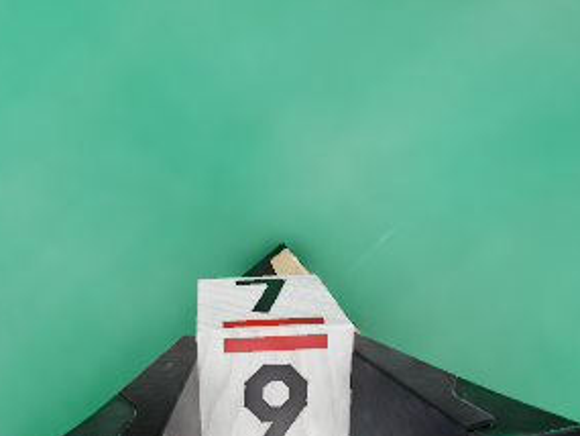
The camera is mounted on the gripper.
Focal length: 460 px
I want the one farther from the camera, point [121, 235] or point [456, 331].
Point [456, 331].
Depth reading at point [544, 35]?
232mm.
Determine whether point [395, 202] is positioned farther from the camera than point [200, 7].
Yes.
